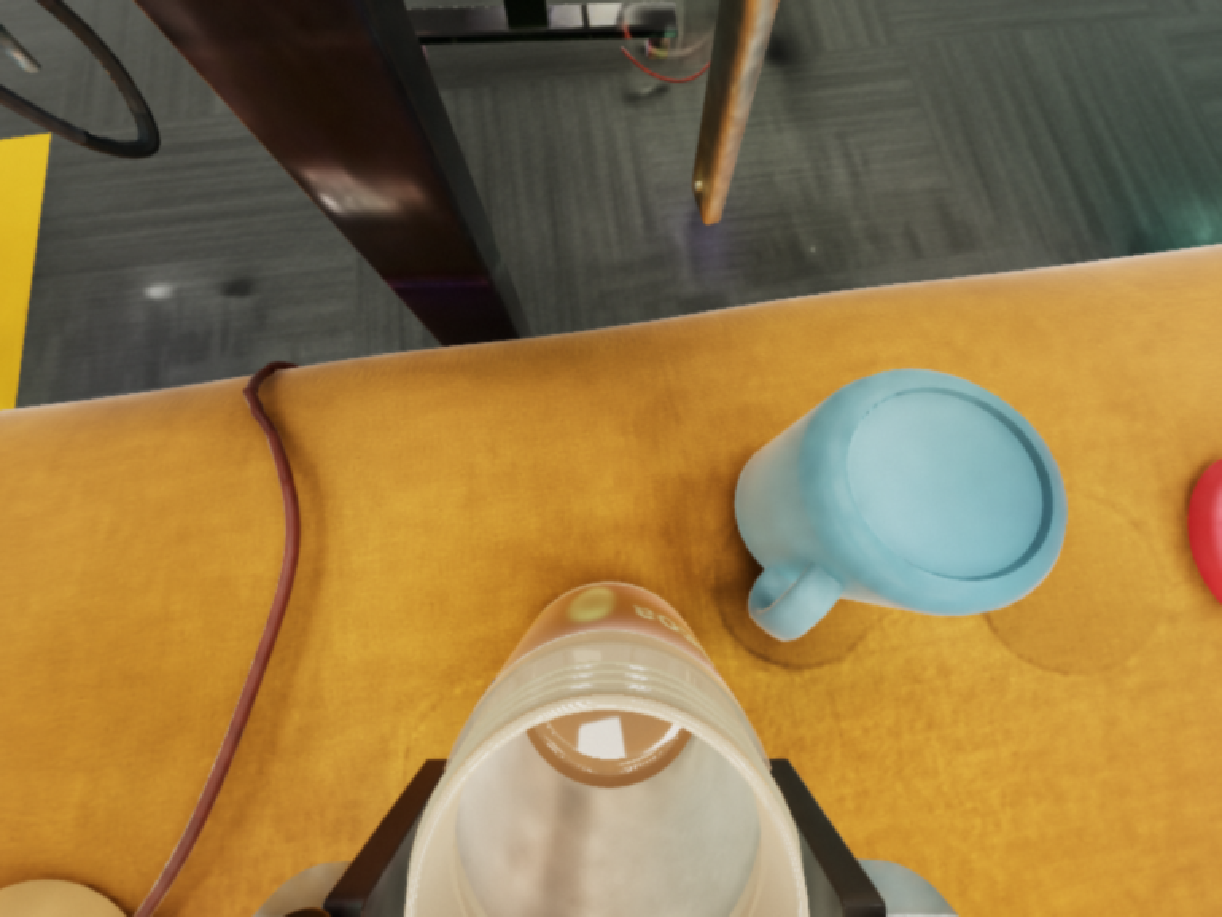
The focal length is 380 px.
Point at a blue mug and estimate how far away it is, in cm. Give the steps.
Position in the image: (976, 502)
Opposite edges: (881, 372), (916, 612)
Apparent size = sqrt((916 - 881)**2 + (612 - 372)**2) = 243 px
Actual size ~ 7.7 cm
Distance from the camera = focal length * actual size / apparent size = 380 * 7.7 / 243 = 12.0 cm
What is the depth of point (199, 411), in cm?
23.1
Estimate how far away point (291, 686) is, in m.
0.188
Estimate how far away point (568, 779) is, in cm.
15.9
